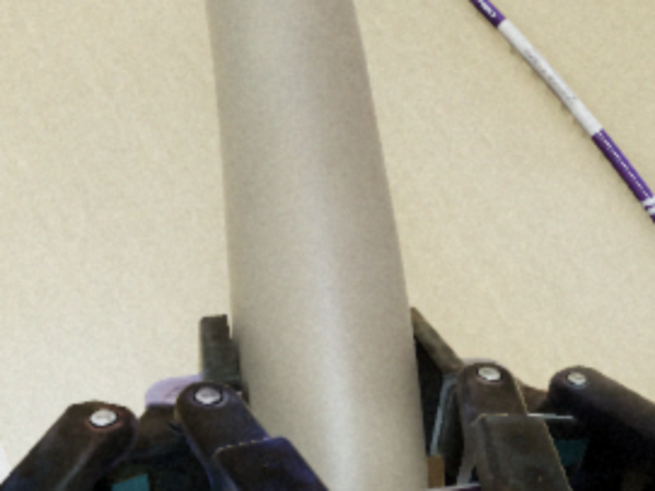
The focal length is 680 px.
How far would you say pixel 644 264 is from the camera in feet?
0.796

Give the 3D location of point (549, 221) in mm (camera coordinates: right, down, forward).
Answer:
(82, -9, 242)

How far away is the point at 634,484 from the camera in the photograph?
113mm

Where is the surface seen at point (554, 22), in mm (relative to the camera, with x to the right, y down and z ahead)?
(107, -98, 288)

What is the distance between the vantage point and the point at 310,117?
0.158m

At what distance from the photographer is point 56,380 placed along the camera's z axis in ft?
0.610

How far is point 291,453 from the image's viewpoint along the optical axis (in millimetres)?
96

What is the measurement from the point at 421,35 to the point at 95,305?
168 millimetres

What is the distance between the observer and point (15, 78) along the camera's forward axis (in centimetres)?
22.7

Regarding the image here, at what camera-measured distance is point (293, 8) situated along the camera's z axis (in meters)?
0.171

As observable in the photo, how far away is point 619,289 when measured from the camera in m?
0.236

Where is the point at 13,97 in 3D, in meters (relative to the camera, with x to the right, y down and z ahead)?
(-0.113, -0.055, 0.223)

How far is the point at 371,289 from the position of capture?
0.143 m
